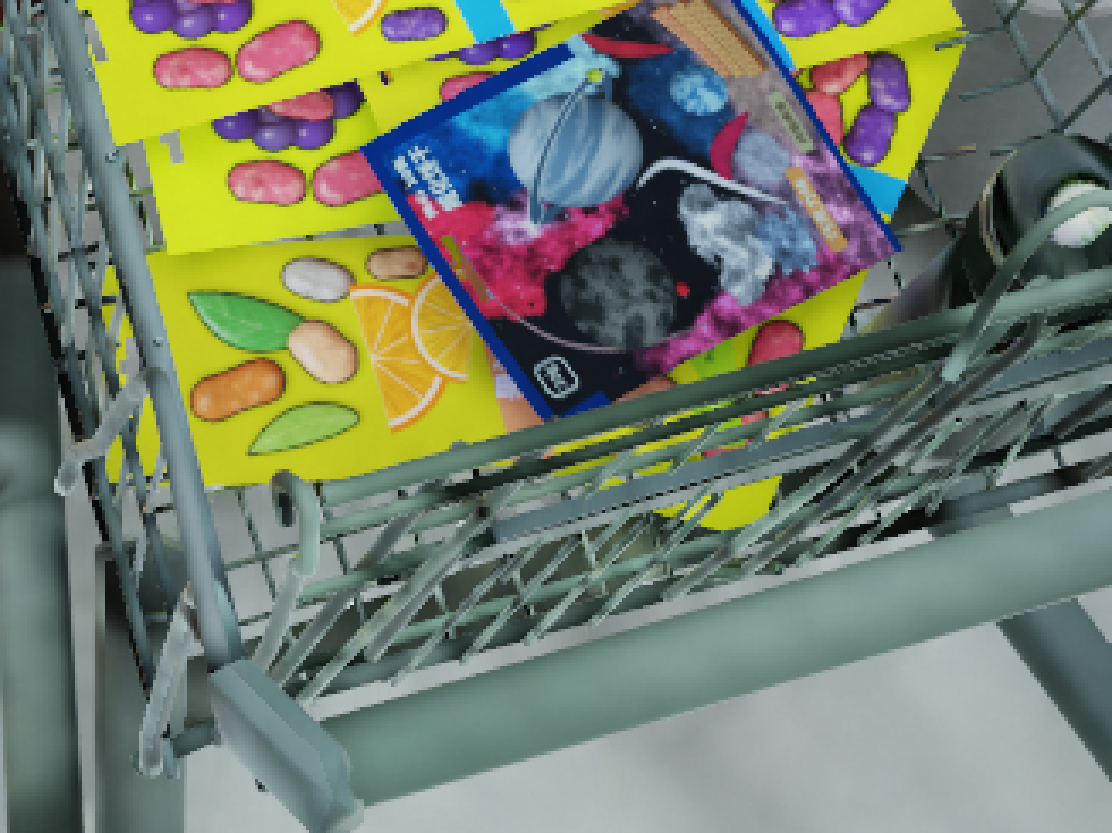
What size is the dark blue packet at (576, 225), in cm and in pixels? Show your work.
True span ~ 15.8 cm
Edge pixels: (450, 292), (808, 104)
Apparent span = sqrt((808 - 450)**2 + (292 - 104)**2) = 404 px
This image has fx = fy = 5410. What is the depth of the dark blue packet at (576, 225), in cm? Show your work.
Distance = focal length * true span / apparent span = 5410 * 15.8 / 404 = 211.6 cm
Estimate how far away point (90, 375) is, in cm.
192.8
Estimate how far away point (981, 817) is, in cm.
240.2
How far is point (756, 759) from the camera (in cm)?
241.4
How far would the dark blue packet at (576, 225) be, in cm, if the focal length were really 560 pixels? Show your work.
Distance = focal length * true span / apparent span = 560 * 15.8 / 404 = 21.9 cm
